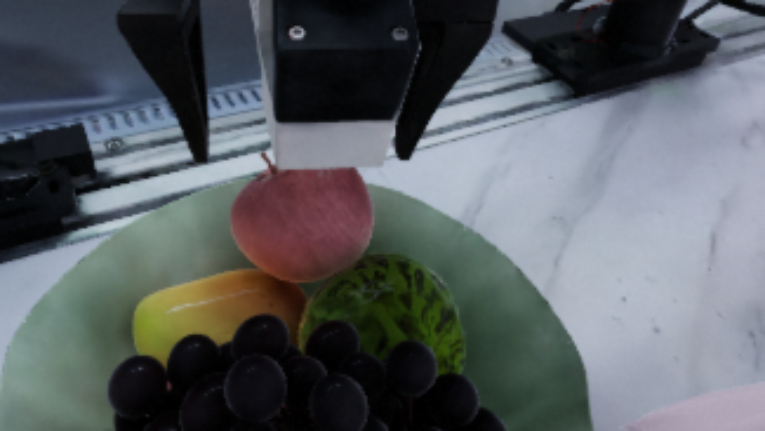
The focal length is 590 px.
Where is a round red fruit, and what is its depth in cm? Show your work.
Position in the image: (300, 231)
Edge pixels: (230, 208), (371, 233)
Span in pixels = √((371 - 230)² + (233 - 208)²) = 143 px
True span ≈ 6.3 cm
Depth = focal length × true span / span in pixels = 590 × 6.3 / 143 = 26.0 cm
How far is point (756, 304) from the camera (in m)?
0.363
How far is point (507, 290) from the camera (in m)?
0.272
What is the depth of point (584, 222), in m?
0.403
